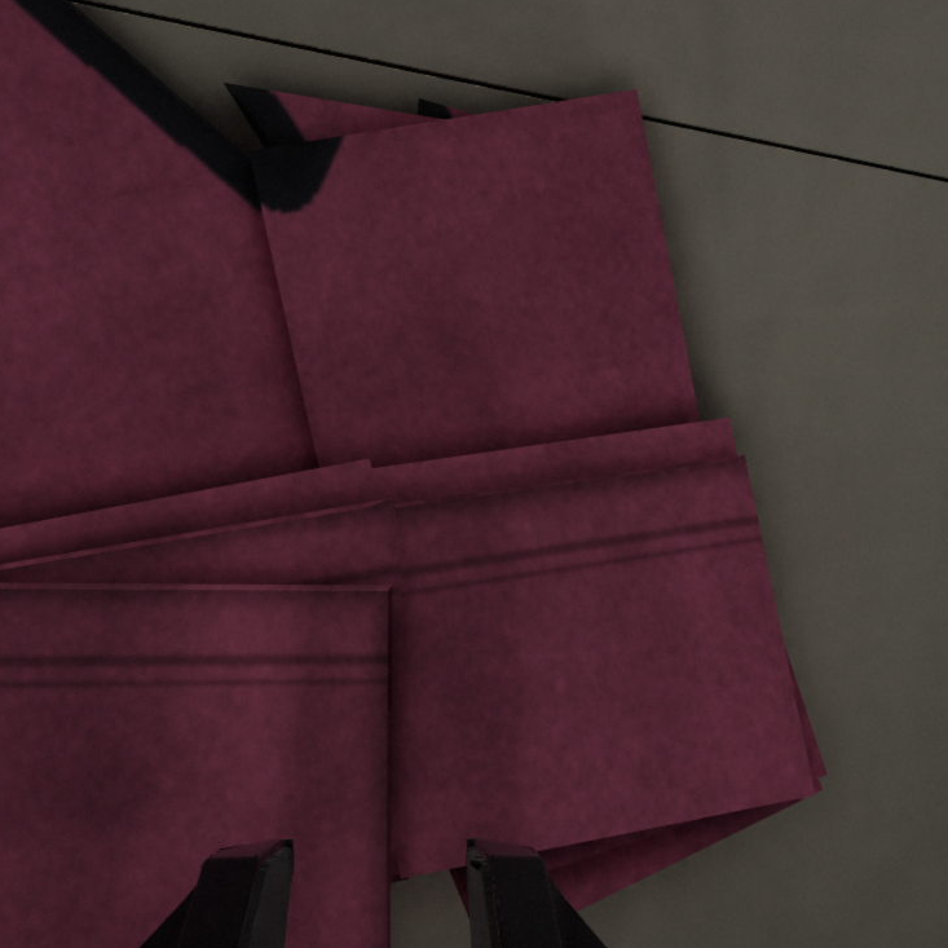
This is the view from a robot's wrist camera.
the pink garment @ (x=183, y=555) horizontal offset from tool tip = Left 0.041 meters
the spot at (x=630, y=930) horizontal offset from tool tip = Right 0.059 meters
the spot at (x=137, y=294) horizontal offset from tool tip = Left 0.054 meters
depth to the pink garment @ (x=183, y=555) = 0.234 meters
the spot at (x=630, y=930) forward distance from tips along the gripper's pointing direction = 0.095 meters
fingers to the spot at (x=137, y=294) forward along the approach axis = 0.081 meters
